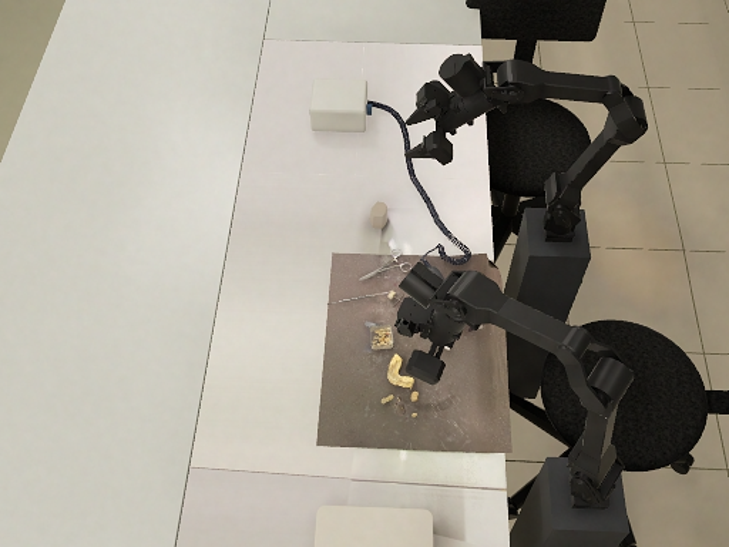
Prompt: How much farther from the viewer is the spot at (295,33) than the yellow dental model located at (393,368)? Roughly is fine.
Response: 2ft

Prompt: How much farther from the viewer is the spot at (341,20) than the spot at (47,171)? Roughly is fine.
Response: 1ft

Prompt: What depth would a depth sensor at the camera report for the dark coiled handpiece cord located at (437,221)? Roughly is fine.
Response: 6ft

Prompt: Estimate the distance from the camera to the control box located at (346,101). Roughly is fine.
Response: 7ft

